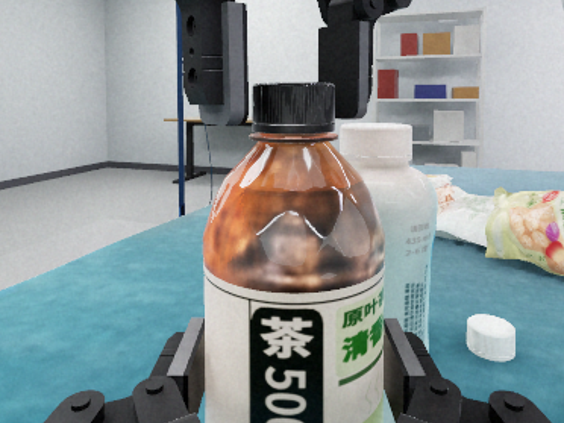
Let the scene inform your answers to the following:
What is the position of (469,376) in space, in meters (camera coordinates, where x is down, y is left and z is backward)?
(0.105, -0.125, -0.312)

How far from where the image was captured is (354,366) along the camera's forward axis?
14.4 centimetres

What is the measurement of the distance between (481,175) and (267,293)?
3.437 ft

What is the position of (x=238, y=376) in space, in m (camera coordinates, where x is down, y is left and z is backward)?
(0.048, 0.013, -0.145)

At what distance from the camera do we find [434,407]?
12.7 centimetres

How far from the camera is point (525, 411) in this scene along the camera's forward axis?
0.410 feet

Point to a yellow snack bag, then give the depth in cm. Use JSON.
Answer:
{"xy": [563, 240], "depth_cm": 44.8}

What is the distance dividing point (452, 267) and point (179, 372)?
41.1 centimetres

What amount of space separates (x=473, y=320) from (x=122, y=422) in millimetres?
286

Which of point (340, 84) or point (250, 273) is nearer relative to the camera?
point (250, 273)

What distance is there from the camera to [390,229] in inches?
8.52

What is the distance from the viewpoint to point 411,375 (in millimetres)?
141

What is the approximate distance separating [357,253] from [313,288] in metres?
0.017

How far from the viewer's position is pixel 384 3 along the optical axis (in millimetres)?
159

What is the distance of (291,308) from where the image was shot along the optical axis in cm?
13.3

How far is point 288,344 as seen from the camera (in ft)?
0.447
